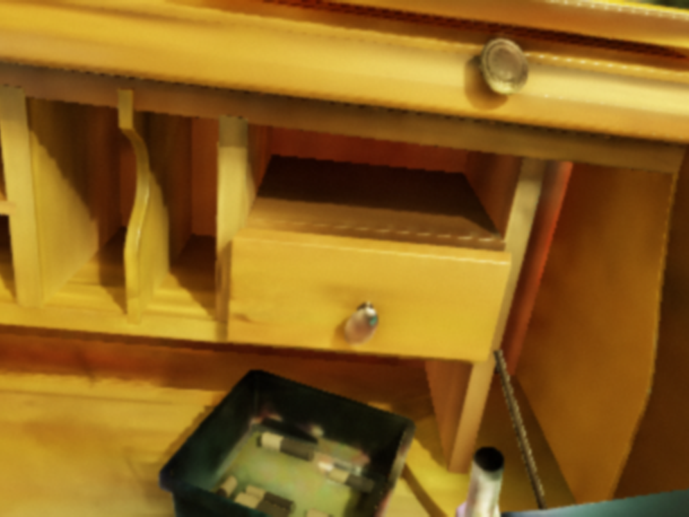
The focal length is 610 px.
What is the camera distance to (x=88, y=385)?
0.620 meters

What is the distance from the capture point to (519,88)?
0.351 metres

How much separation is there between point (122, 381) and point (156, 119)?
29.1 centimetres

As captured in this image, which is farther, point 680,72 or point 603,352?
point 603,352

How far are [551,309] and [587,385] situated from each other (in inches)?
4.30

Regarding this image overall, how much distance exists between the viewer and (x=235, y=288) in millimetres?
447

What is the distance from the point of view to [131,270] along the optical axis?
17.95 inches

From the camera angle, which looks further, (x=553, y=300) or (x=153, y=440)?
(x=553, y=300)

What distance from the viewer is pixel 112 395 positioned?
62.7cm

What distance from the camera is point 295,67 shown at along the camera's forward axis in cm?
35.8

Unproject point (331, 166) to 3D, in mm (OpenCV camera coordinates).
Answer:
(-13, -89, 586)

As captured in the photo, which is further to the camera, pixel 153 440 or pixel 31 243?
pixel 153 440

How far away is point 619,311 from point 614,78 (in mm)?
203

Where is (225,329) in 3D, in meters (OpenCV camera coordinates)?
(-0.093, 0.056, 0.483)

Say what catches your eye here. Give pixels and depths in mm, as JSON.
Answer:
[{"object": "small battery", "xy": [248, 490], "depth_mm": 518}, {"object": "large battery", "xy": [307, 451], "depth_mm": 563}]

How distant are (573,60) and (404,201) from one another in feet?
0.605

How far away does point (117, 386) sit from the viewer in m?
0.622

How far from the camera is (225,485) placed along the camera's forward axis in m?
0.520
